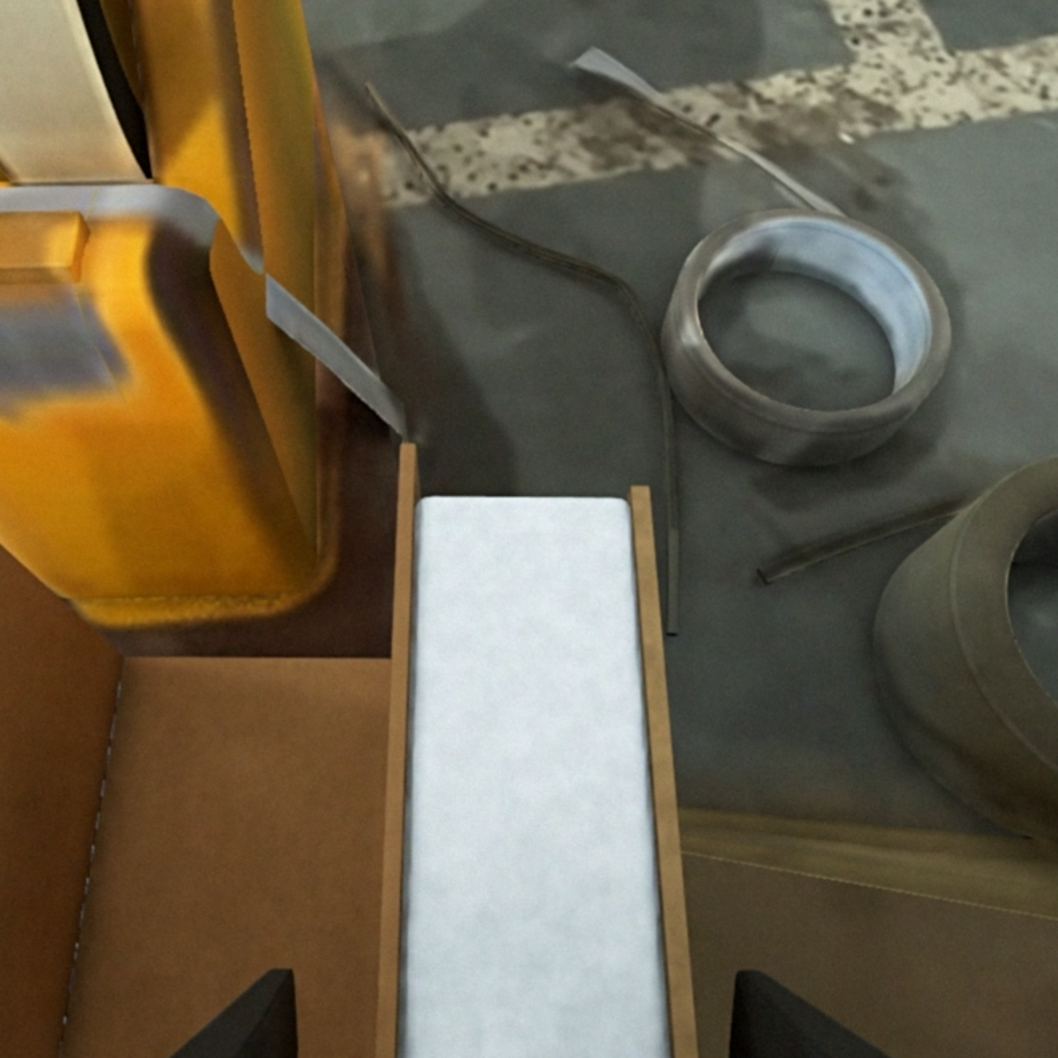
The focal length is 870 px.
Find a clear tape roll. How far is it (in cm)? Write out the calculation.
Position in the image: (855, 253)
Edges: (673, 294), (937, 382)
Span in the image = √((937 - 673)² + (382 - 294)²) = 278 px
Actual span ≈ 8.9 cm
Distance = focal length · actual span / span in the image = 870 · 8.9 / 278 = 27.9 cm
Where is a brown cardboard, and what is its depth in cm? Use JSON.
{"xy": [669, 836], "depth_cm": 9.4}
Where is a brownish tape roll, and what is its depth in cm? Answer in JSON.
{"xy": [1018, 773], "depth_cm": 22.2}
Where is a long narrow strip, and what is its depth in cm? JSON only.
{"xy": [674, 606], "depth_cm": 27.3}
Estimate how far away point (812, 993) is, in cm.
20.0
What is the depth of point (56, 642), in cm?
16.5
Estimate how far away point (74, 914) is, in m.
0.176
